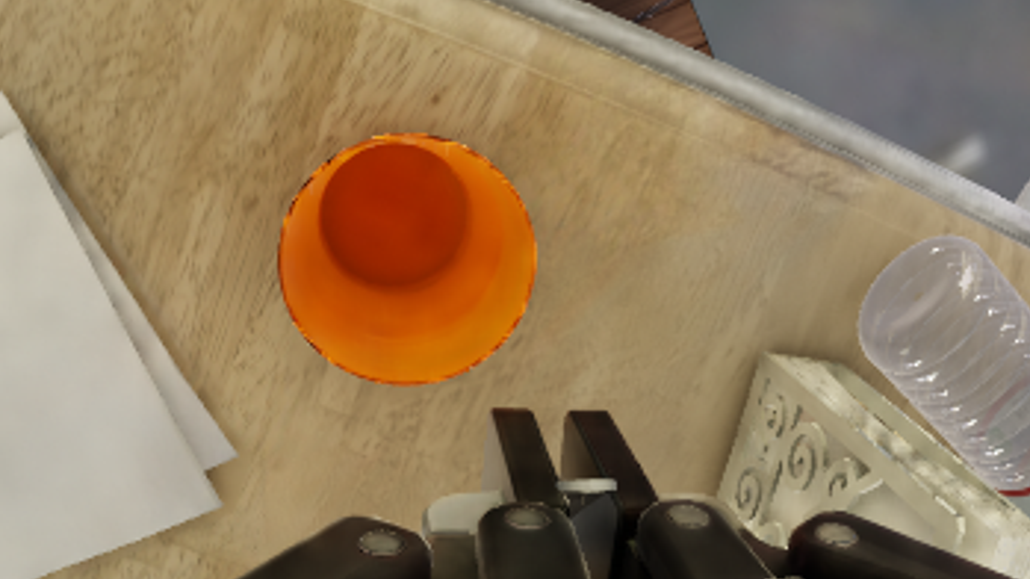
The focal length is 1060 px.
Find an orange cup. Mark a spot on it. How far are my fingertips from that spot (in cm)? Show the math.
Where the fingertips would meet: at (539, 462), depth ~ 17.2 cm
Orange cup: at (396, 270), depth ~ 39.5 cm
Ahead = object depth - fingertip depth = 39.5 - 17.2 = 22.3 cm
Right of the fingertips ~ -2.8 cm
Down from the fingertips ~ -3.1 cm
Straight-line distance = sqrt(ahead**2 + right**2 + down**2) = sqrt(22.3**2 + (-2.8)**2 + (-3.1)**2) = 22.7 cm
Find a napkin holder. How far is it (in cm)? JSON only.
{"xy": [993, 542], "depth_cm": 25.9}
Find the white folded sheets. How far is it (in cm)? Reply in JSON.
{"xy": [10, 302], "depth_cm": 38.6}
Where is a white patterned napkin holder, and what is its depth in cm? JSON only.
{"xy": [928, 500], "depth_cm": 28.4}
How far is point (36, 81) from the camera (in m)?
0.37
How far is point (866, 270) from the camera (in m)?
0.41
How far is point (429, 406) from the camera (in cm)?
41.1
